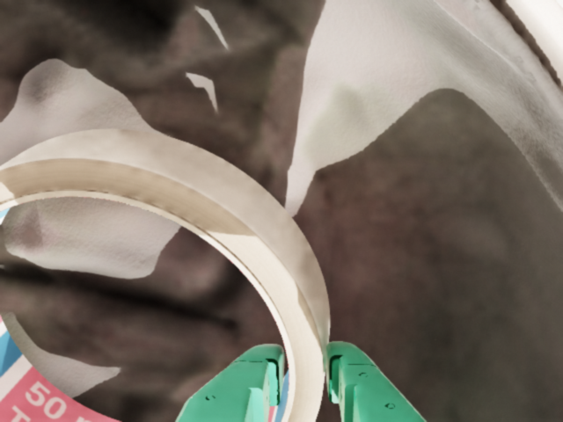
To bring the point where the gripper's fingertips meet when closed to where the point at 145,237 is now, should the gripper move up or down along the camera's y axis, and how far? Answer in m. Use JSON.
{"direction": "up", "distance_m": 0.023}

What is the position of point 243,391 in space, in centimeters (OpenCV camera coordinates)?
(-0.7, 3.3, 10.9)

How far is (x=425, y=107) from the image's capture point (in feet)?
0.420

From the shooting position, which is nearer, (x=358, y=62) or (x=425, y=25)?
(x=425, y=25)

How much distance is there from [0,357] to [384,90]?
0.373 feet

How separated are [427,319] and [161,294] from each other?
75 millimetres

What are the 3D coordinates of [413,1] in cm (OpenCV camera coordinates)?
(2.2, -3.4, 9.9)

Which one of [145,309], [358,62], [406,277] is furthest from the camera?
[145,309]

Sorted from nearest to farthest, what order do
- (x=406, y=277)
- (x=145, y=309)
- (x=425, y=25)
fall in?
(x=425, y=25)
(x=406, y=277)
(x=145, y=309)

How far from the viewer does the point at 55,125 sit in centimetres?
15.1

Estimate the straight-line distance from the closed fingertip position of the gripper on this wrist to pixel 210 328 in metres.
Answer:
0.048

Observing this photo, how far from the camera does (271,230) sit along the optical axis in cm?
11.7

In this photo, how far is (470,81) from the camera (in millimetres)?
104

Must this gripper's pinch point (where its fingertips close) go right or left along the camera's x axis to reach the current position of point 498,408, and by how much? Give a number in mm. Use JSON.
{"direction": "right", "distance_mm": 53}

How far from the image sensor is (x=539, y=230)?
4.42 inches

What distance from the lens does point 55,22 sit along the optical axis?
134mm

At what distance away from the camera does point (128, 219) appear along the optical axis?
160 mm

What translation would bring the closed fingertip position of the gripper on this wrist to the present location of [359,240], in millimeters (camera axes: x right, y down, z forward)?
(24, -23, 27)

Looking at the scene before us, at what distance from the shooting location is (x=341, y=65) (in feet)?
0.438

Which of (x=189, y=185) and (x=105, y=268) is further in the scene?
(x=105, y=268)

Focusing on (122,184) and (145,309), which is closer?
(122,184)

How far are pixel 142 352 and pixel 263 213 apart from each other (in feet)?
0.244

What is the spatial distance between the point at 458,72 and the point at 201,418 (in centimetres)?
7.5

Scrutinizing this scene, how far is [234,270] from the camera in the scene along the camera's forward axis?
164 mm

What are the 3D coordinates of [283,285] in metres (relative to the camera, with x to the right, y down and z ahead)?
(0.000, 0.014, 0.115)

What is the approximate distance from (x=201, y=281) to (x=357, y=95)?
0.215 feet

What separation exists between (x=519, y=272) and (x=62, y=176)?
93 millimetres
